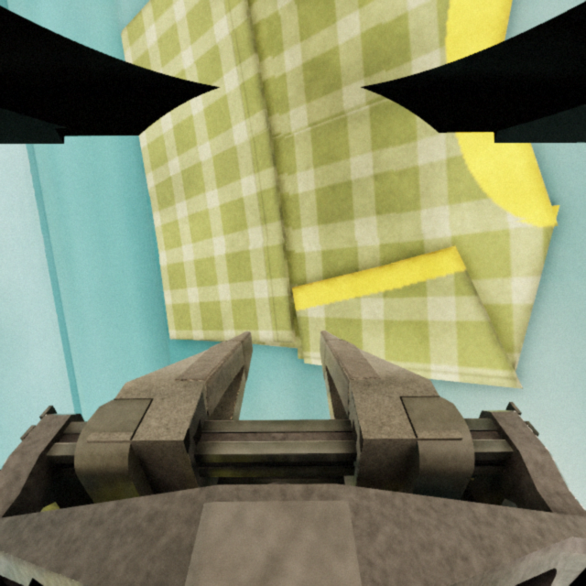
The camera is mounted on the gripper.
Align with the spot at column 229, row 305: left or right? left
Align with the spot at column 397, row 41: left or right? right
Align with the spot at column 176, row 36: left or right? left
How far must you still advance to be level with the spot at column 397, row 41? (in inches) 3.0
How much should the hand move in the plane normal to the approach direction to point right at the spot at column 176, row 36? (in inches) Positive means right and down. [-3.7, -6.9]
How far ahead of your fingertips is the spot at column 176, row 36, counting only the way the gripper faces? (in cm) 18.5
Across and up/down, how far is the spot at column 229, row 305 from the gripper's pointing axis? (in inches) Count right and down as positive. [-2.0, 1.1]
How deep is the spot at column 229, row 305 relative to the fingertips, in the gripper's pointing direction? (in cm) 7.9
